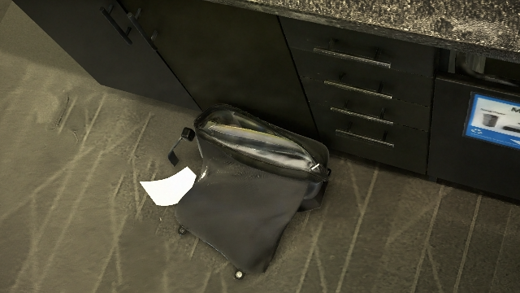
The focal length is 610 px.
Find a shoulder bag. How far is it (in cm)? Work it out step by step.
Pixel: (293, 172)
Opposite edges: (181, 134), (291, 220)
Apparent span = sqrt((291 - 181)^2 + (220 - 134)^2) = 140 px
Actual span ≈ 40.8 cm
Distance = focal length * actual span / apparent span = 610 * 40.8 / 140 = 177.8 cm
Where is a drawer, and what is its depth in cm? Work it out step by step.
Pixel: (349, 75)
Opposite edges: (296, 67), (433, 88)
Apparent span = sqrt((433 - 296)^2 + (88 - 67)^2) = 139 px
Actual span ≈ 30.9 cm
Distance = focal length * actual span / apparent span = 610 * 30.9 / 139 = 135.6 cm
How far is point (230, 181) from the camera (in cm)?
179.4
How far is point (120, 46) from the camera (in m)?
1.65
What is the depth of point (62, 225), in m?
2.03
